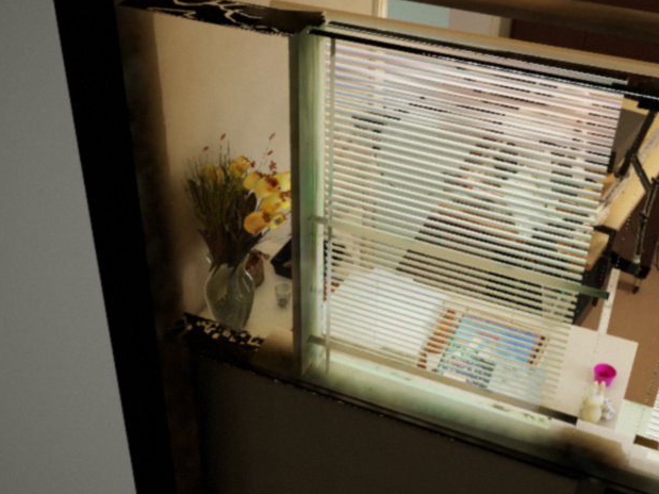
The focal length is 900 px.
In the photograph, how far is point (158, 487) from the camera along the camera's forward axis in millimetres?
2659

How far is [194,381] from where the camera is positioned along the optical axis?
8.318 feet

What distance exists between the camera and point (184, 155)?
217.7 cm

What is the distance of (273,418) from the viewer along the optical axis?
8.138 ft

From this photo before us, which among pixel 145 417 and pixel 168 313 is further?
pixel 145 417

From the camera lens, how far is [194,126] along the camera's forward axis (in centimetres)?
218.4

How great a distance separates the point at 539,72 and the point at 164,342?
4.029 feet

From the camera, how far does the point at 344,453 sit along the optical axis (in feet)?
7.985

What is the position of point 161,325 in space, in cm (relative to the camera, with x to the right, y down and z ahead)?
(-42.8, 19.9, 228.3)

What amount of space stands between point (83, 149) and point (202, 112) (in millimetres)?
325

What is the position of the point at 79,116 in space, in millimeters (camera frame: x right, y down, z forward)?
(-548, -286, 1970)

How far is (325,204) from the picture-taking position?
320.7 cm

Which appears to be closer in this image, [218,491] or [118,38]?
[118,38]

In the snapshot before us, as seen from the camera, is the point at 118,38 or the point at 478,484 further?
the point at 478,484

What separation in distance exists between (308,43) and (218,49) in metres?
0.542

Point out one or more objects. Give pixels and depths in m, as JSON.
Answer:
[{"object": "small glass", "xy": [281, 287], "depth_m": 2.501}, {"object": "rabbit figurine", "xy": [592, 396], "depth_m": 2.124}, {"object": "flower bouquet", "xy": [236, 220], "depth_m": 2.197}]

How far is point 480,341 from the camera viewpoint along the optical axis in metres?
2.310

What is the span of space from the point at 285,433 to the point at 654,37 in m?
1.510
